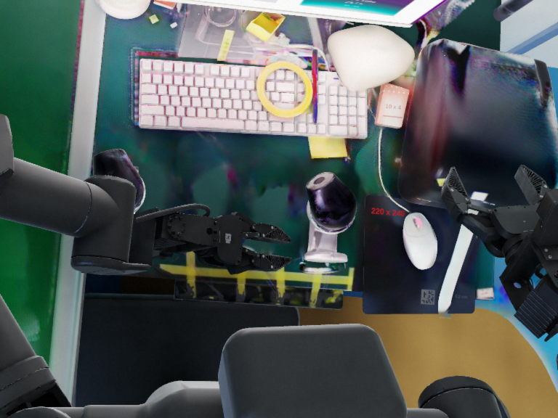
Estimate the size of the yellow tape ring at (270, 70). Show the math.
Actual size ≈ 10.5 cm
Edges: (284, 60), (284, 117)
Apparent size = 117 - 60 = 57 px
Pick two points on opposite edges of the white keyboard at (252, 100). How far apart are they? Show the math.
Actual size ≈ 12.4 cm
Edges: (251, 133), (255, 66)
Apparent size = √((255 - 251)² + (133 - 66)²) = 67 px
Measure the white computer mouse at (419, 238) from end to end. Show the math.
Actual size ≈ 10.9 cm
Edges: (414, 212), (425, 269)
Apparent size = √((425 - 414)² + (269 - 212)²) = 58 px
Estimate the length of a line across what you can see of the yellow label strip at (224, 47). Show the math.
Actual size ≈ 6.0 cm
Edges: (220, 60), (230, 30)
Apparent size = √((230 - 220)² + (60 - 30)²) = 32 px
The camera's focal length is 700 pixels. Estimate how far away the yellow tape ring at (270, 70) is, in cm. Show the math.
Depth = focal length · actual size / apparent size = 700 · 10.5 / 57 = 128.9 cm
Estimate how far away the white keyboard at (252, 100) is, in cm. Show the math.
Depth = focal length · actual size / apparent size = 700 · 12.4 / 67 = 129.6 cm
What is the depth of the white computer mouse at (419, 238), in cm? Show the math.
Depth = focal length · actual size / apparent size = 700 · 10.9 / 58 = 131.6 cm
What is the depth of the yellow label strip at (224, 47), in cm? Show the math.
Depth = focal length · actual size / apparent size = 700 · 6.0 / 32 = 131.2 cm
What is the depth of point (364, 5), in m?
1.184
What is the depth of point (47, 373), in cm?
67.0
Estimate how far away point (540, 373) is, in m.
2.175
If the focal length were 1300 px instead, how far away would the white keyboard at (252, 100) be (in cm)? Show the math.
Depth = focal length · actual size / apparent size = 1300 · 12.4 / 67 = 240.6 cm
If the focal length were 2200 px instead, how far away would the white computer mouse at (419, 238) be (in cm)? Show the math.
Depth = focal length · actual size / apparent size = 2200 · 10.9 / 58 = 413.4 cm
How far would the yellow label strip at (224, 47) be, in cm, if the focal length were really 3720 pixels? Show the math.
Depth = focal length · actual size / apparent size = 3720 · 6.0 / 32 = 697.5 cm
